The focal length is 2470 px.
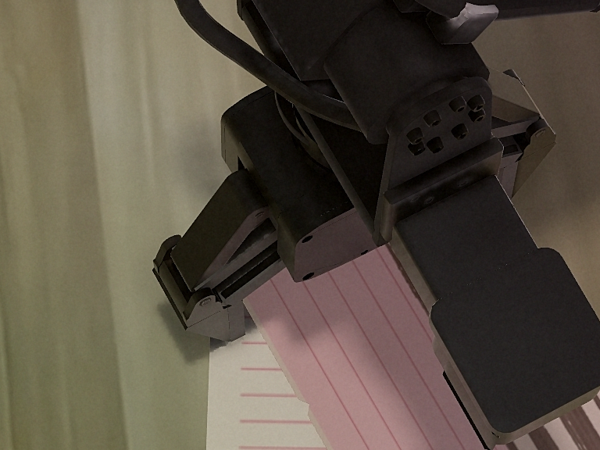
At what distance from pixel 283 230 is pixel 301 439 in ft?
0.344

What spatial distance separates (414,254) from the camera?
2.487 feet

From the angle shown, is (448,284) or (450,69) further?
(448,284)

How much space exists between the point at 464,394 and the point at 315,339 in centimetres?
15.0

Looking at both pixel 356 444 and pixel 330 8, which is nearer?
pixel 330 8

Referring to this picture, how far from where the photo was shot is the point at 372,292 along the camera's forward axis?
909 millimetres

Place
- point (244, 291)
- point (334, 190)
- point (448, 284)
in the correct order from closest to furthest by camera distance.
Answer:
point (448, 284), point (334, 190), point (244, 291)

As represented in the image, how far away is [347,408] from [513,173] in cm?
10.5

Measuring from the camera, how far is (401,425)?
0.890 meters

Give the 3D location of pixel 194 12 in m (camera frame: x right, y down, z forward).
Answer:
(-0.034, -0.068, 0.787)

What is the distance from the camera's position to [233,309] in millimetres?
875

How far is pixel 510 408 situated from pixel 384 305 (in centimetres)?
16.9

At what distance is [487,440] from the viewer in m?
0.761

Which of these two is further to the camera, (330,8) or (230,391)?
(230,391)

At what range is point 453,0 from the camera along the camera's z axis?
700 millimetres

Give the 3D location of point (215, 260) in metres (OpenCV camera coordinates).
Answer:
(-0.029, 0.012, 0.840)

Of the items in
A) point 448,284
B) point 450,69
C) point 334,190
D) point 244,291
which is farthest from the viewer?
point 244,291

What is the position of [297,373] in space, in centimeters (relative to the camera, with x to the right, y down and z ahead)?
(-0.1, 5.4, 89.8)

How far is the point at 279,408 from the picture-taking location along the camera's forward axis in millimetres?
894

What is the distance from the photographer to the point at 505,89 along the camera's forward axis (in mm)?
857

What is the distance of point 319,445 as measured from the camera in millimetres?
888

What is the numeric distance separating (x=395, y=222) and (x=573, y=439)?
0.165 meters

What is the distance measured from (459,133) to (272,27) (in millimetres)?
64
